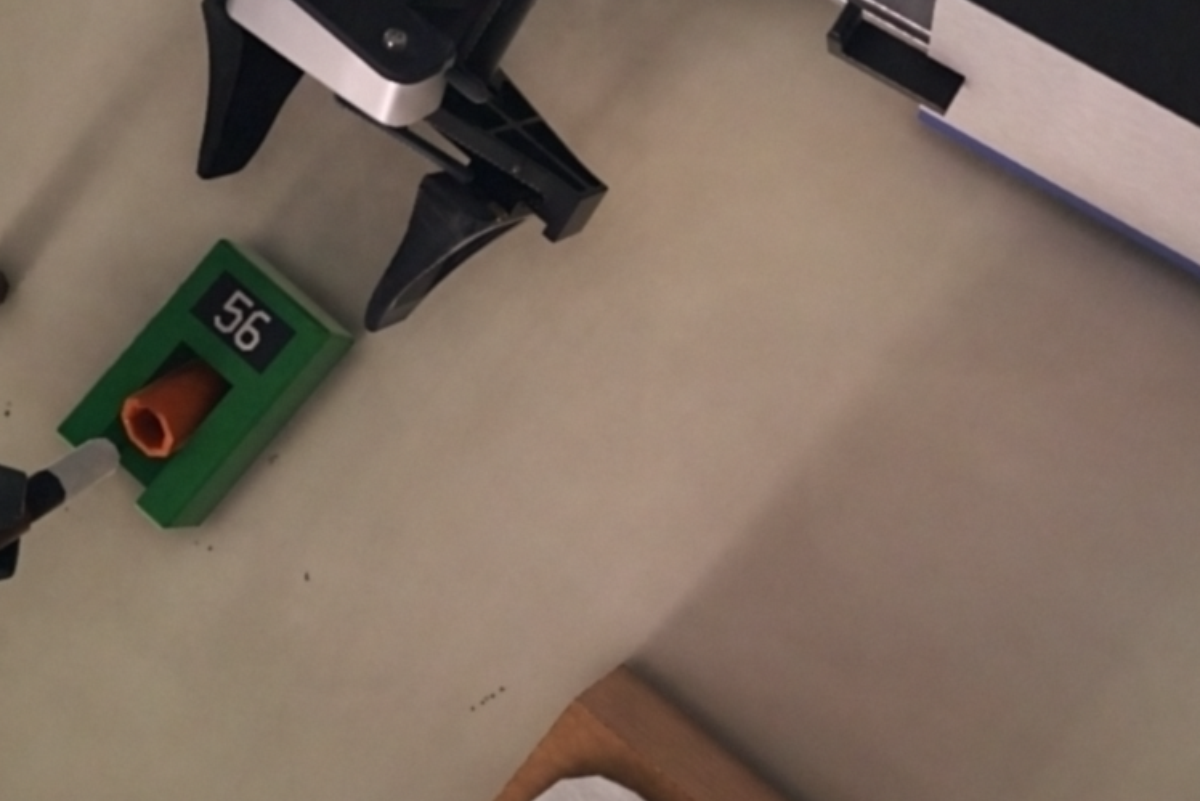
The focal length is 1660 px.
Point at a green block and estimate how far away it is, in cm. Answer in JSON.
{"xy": [172, 418], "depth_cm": 58.4}
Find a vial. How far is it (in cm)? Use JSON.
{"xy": [97, 456], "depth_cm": 56.5}
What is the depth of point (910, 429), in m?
0.603
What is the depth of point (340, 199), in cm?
63.3
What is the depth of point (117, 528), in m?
0.622
